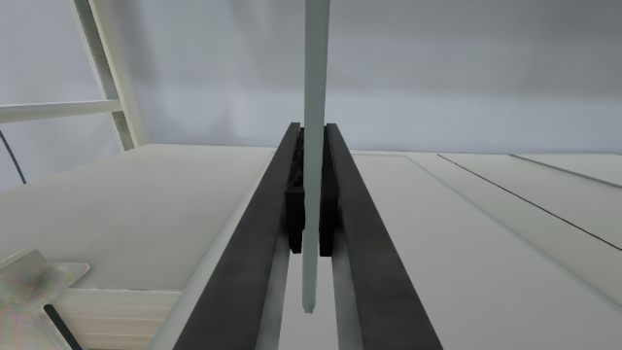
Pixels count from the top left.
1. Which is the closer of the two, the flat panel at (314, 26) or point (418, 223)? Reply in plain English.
Closer: the flat panel at (314, 26)
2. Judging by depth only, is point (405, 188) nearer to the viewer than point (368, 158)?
yes
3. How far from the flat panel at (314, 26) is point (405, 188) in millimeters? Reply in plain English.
294 mm or so.
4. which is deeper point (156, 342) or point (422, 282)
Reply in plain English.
That would be point (422, 282).
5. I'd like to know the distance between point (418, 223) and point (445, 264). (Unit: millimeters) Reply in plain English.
56 mm or so.
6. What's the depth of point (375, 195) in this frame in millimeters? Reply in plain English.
Roughly 270 mm.
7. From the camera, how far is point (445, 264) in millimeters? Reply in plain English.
I'd say 165 mm.
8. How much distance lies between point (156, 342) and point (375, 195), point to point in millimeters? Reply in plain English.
Close to 241 mm.
